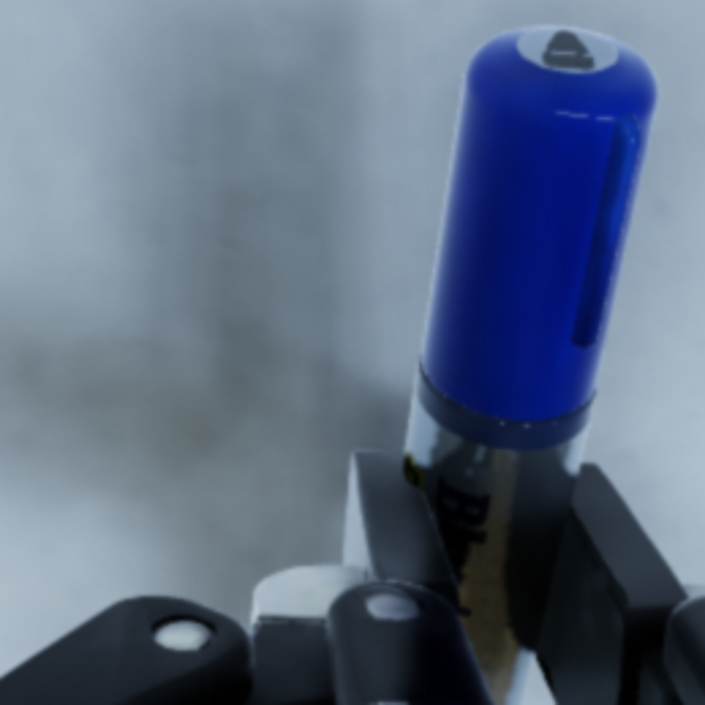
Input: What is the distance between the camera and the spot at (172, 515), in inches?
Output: Around 7.6 in.
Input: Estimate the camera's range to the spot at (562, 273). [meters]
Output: That's 0.132 m.
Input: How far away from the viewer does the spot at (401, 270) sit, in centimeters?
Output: Somewhere near 17.3 cm.
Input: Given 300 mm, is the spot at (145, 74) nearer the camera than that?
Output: Yes.
